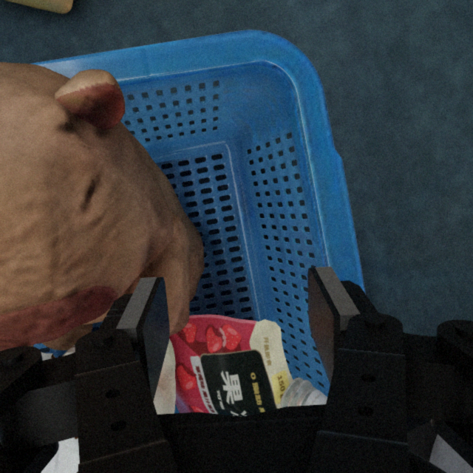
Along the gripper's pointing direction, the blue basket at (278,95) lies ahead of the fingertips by 13 cm.
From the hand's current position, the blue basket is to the right.
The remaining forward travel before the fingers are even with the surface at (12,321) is 1 cm.
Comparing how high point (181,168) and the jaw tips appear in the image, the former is higher.
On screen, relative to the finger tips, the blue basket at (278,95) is higher.
